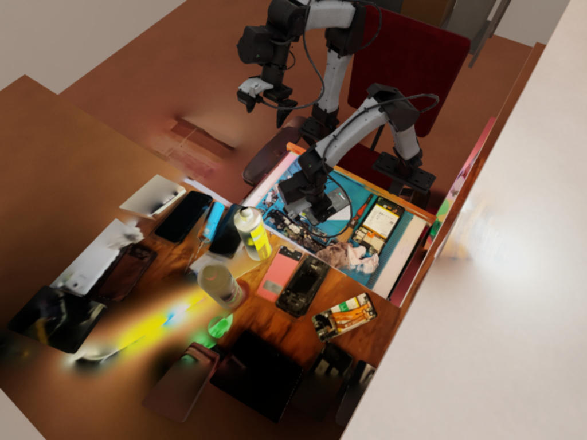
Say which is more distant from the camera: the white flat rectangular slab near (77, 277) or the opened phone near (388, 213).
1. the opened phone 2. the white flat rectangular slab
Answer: 1
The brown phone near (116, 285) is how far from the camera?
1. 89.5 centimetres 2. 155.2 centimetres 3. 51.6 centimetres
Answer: 1
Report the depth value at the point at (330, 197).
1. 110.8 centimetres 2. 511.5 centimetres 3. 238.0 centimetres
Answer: 1
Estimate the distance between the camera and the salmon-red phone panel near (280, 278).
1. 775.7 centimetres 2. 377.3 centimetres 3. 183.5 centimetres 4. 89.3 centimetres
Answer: 4
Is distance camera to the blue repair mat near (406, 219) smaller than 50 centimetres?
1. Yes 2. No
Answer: 2
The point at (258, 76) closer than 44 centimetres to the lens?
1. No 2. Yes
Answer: 1
